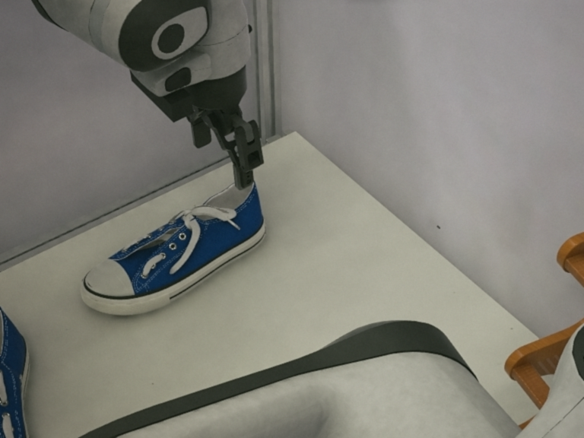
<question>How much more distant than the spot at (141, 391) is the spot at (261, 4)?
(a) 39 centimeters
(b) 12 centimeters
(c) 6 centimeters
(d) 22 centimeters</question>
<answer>(d)</answer>
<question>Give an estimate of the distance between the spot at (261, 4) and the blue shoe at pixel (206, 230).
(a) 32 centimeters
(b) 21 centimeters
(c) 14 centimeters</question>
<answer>(a)</answer>
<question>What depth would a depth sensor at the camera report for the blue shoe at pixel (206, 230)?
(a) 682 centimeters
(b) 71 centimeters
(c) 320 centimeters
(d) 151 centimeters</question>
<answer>(d)</answer>
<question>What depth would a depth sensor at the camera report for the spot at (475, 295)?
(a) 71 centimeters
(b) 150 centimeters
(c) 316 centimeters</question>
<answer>(b)</answer>
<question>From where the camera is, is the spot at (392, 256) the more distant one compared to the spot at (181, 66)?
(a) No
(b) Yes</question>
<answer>(b)</answer>
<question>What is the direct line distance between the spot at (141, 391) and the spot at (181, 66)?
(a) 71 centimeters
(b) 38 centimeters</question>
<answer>(b)</answer>
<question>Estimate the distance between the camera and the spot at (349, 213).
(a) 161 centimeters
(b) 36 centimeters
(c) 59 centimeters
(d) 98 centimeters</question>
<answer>(a)</answer>
